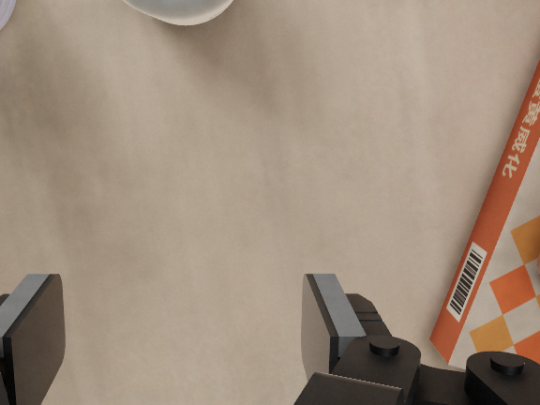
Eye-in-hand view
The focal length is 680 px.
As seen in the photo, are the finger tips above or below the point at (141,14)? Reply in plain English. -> The finger tips appear below the point at (141,14) in the photo.
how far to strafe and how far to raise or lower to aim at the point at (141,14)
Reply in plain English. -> 2.7 cm left and 7.2 cm up in the end effector's frame.
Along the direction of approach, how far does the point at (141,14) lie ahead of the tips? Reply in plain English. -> The point at (141,14): 17.5 cm.
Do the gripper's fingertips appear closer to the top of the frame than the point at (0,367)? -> Yes.
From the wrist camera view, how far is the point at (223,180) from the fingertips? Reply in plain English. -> Close to 17.6 cm.
